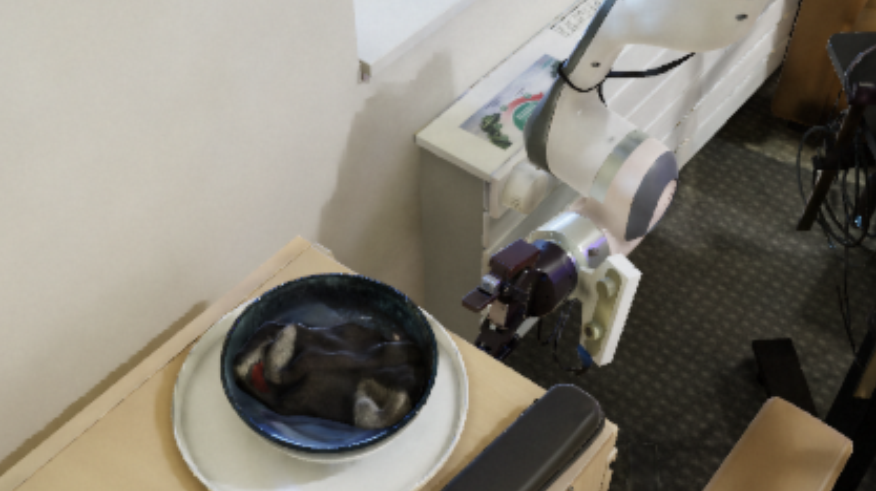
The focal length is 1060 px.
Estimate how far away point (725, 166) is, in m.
2.294
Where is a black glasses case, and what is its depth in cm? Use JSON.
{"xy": [543, 427], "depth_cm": 91.6}
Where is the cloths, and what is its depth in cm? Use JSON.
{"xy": [349, 378], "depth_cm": 94.2}
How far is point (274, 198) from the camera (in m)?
1.223
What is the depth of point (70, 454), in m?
0.928
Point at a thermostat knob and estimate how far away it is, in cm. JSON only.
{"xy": [528, 194], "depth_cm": 137.1}
